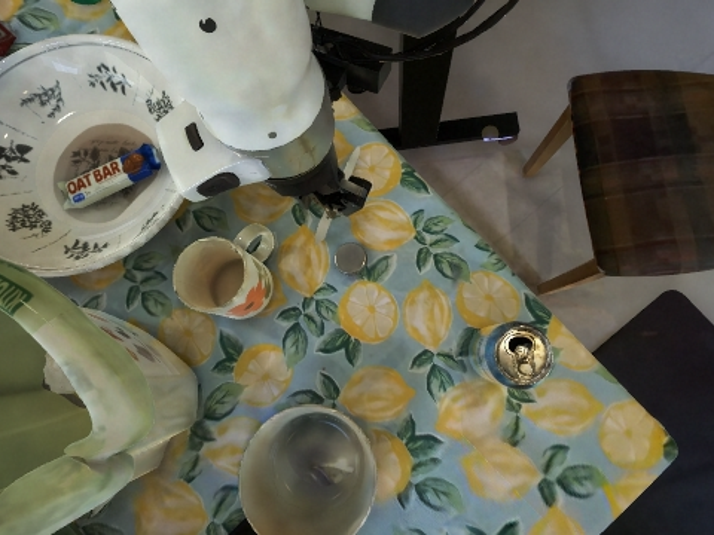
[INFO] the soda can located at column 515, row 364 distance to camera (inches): 15.0
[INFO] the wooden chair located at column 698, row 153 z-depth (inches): 32.0
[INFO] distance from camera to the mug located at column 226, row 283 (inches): 21.2
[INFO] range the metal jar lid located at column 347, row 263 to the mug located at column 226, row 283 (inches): 6.2
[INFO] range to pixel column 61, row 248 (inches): 21.6
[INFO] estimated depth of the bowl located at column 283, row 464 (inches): 19.3
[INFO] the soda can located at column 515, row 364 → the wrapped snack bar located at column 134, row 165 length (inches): 20.9
